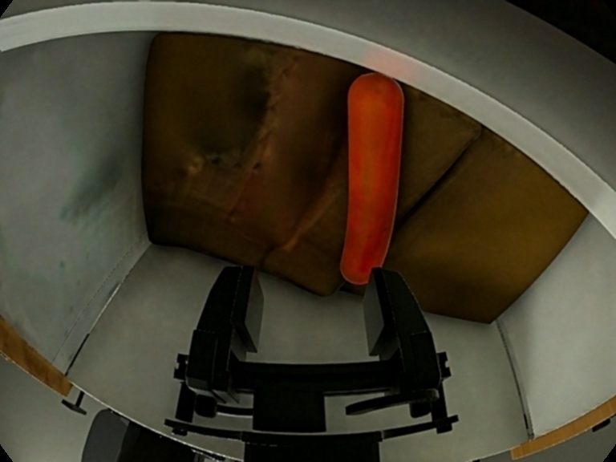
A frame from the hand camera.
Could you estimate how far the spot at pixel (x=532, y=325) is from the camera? 152 millimetres
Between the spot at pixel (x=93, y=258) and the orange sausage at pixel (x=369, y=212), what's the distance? 148 millimetres
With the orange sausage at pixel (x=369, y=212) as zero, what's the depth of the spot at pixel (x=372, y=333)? -20 millimetres
